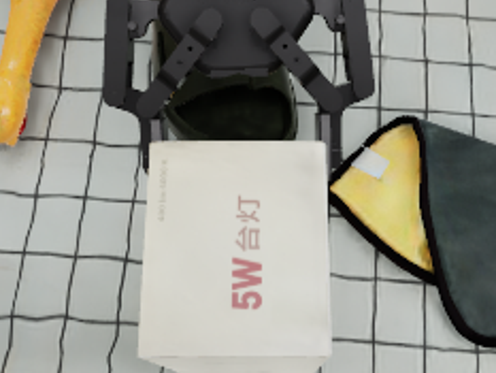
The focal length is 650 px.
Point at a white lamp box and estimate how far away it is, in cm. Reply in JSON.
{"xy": [248, 201], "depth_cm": 29.4}
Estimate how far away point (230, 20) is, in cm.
34.5
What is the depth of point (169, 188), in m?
0.297
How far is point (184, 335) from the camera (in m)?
0.277
